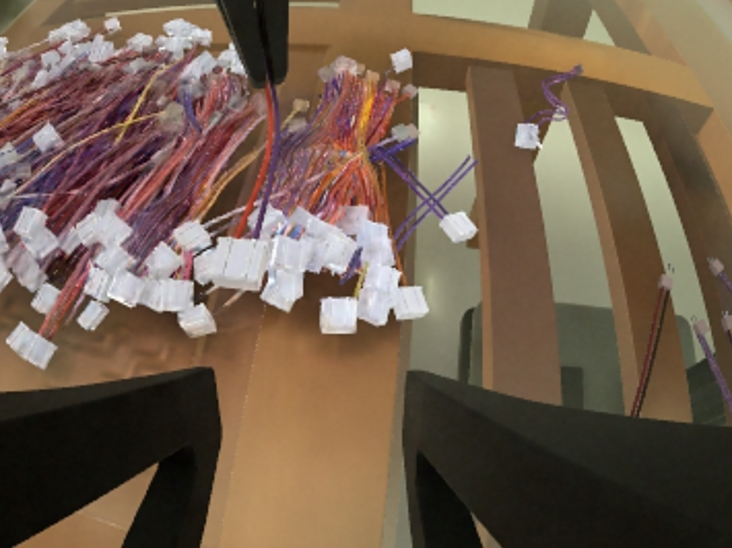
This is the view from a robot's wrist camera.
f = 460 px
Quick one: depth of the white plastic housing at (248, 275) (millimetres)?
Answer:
approximately 82 millimetres
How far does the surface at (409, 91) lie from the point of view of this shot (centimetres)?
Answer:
approximately 19.3 centimetres
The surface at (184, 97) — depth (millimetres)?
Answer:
approximately 173 millimetres
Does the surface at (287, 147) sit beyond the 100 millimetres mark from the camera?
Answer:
yes
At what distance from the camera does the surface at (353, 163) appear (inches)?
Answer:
approximately 6.0 inches
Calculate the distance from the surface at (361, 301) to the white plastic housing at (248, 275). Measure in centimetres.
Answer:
approximately 5.8 centimetres
